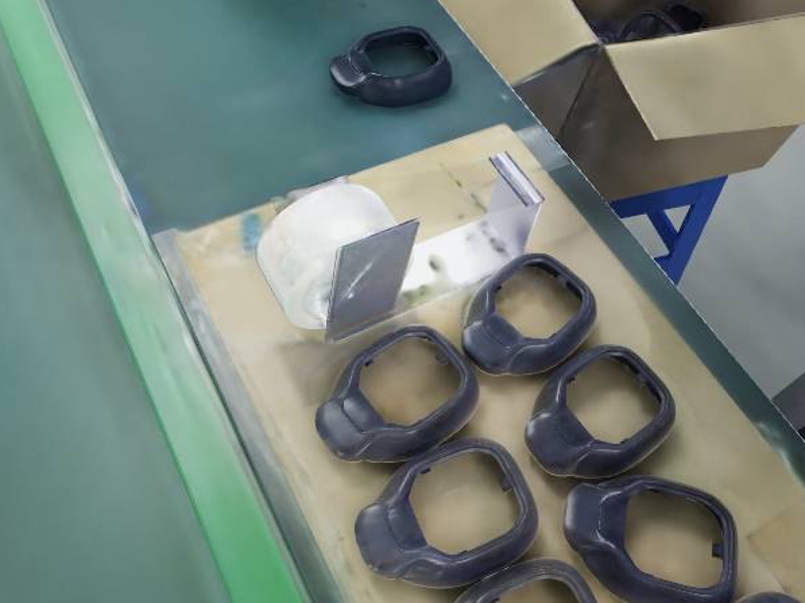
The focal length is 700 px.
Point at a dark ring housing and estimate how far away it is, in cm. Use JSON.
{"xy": [494, 356], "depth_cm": 52.4}
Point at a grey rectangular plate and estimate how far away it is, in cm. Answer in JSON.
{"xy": [370, 277], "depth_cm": 48.2}
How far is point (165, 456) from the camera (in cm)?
48.6
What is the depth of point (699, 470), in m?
0.524
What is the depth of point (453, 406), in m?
0.490
